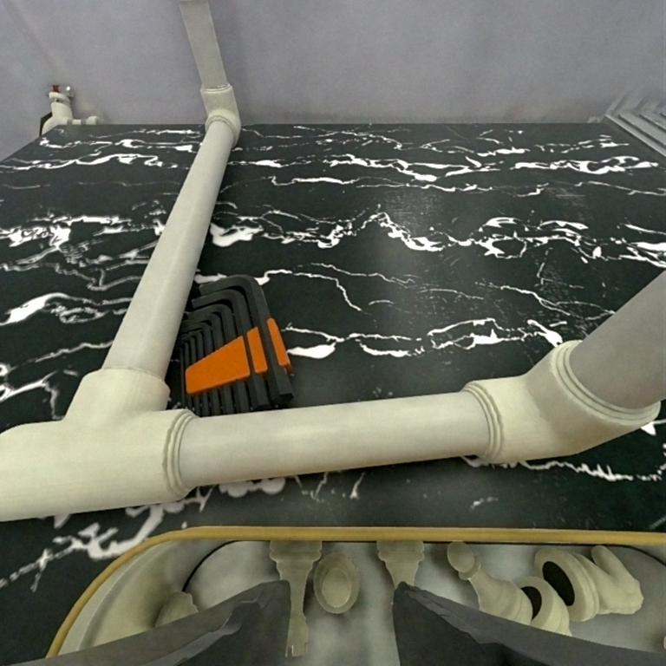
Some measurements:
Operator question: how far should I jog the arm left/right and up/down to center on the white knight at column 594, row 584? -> 81 mm to the right, 17 mm down
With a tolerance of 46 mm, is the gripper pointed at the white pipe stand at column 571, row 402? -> no
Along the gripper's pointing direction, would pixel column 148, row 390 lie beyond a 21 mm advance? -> yes
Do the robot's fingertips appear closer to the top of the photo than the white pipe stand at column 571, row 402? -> no
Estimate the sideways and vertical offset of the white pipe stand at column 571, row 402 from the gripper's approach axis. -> 78 mm to the right, 38 mm up
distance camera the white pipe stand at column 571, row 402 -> ~96 mm
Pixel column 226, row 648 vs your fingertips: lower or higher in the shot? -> lower
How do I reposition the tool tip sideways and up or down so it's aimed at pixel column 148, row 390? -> 80 mm to the left, 33 mm up
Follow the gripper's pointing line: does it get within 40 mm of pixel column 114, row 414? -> no
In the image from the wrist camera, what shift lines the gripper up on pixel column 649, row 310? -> 80 mm to the right, 69 mm up
